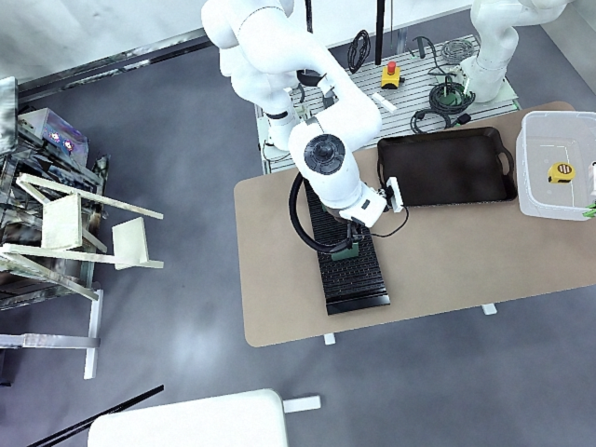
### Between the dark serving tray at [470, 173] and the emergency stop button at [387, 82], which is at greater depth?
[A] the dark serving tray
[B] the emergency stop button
B

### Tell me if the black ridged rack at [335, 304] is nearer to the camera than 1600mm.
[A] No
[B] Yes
B

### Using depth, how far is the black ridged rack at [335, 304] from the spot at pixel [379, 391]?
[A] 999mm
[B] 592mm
A

